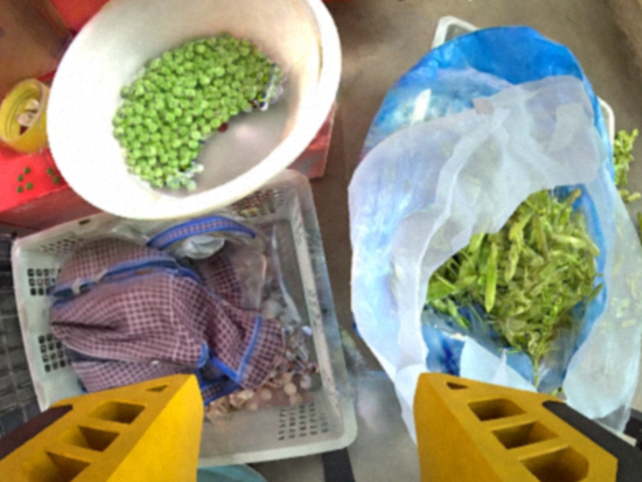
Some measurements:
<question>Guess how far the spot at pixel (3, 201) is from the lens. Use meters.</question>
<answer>roughly 0.354 m</answer>
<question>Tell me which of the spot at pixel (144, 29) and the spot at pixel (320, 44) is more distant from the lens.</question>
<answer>the spot at pixel (144, 29)</answer>
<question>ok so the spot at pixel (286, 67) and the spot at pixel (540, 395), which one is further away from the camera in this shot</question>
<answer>the spot at pixel (286, 67)</answer>
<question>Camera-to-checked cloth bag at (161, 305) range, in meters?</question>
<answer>roughly 0.369 m</answer>
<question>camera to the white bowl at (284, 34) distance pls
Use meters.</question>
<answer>roughly 0.329 m</answer>
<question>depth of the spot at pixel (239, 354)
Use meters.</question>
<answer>roughly 0.426 m</answer>
